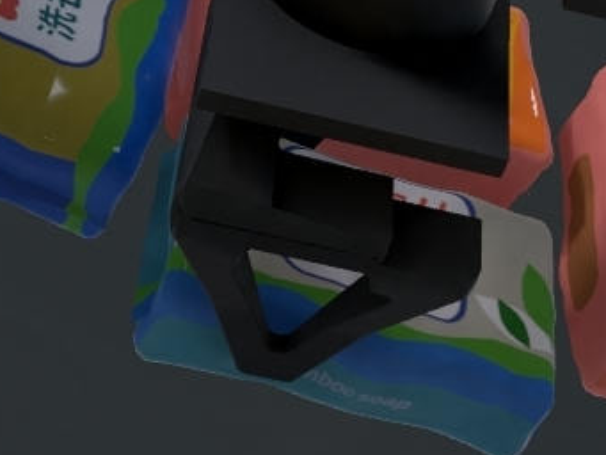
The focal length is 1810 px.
The blue yellow soap packet seen at <84, 29> is at a depth of 48.2 cm.
The picture puts pixel <477, 23> at a depth of 39.1 cm.
From the viewpoint of this photo, pixel <359, 141> is 37.1 cm away.
Of pixel <461, 109> and pixel <436, 336>, the camera is closer to pixel <461, 109>.
Of pixel <374, 86> and pixel <114, 89>, the one with the larger depth is pixel <114, 89>.
Pixel <498, 107> lies at roughly 38.1 cm from the camera.
